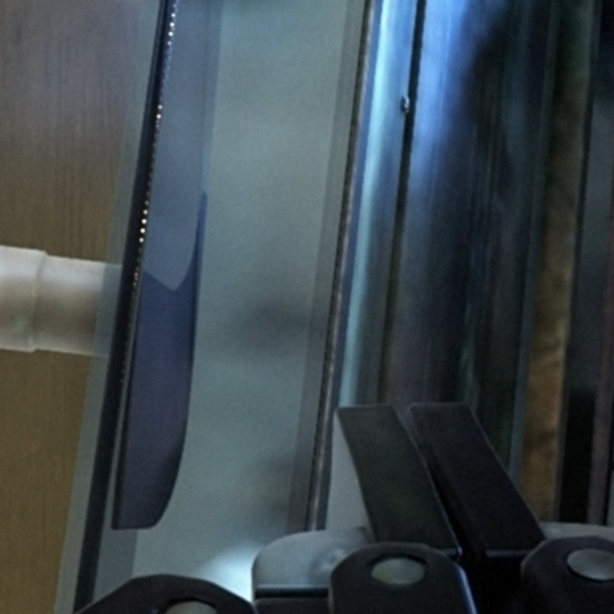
- How far is point (580, 596) from me, looking through this camera? Round it. Say it as you would aloud.
- Twelve centimetres
- In this image, which is closer: point (64, 521) or point (533, 271)?
- Point (64, 521)
- Identify whichever of point (429, 500) and point (532, 49) lies farther from the camera.
- Point (532, 49)
- Which of point (419, 259) and point (150, 581) is the camera farther from?
- Point (419, 259)
